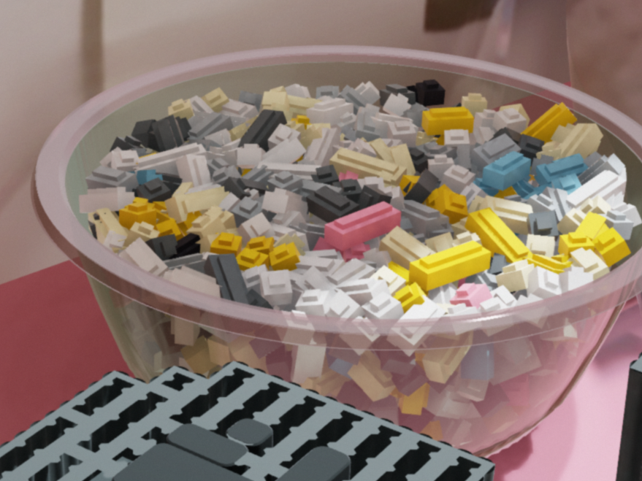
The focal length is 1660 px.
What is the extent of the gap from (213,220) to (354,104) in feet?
0.31

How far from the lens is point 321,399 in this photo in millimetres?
264

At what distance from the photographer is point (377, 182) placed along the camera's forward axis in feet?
1.43

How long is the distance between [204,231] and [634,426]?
0.506 feet

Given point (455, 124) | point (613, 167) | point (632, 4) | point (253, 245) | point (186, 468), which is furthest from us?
point (632, 4)

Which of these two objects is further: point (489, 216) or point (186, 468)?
point (489, 216)

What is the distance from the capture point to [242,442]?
9.95 inches

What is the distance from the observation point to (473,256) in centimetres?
39.7

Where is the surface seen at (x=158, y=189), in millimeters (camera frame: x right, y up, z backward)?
(-42, 13, -427)

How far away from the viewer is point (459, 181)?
1.439ft

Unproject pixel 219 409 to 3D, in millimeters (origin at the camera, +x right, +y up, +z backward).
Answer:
(-16, -27, -260)

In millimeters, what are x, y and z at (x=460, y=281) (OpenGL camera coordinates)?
(34, -10, -402)

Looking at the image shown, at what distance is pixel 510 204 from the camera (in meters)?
0.42

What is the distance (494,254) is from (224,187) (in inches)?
2.82

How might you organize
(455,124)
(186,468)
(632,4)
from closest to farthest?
(186,468), (455,124), (632,4)

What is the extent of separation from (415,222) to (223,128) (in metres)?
0.07

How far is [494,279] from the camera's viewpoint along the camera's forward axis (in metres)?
0.40

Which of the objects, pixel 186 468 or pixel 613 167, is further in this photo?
pixel 613 167

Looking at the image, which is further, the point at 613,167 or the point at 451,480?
the point at 613,167

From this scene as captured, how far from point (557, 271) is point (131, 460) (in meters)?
0.16

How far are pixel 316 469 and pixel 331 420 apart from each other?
2.0 centimetres

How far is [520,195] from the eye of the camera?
1.411 ft

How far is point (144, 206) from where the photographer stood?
0.41 m
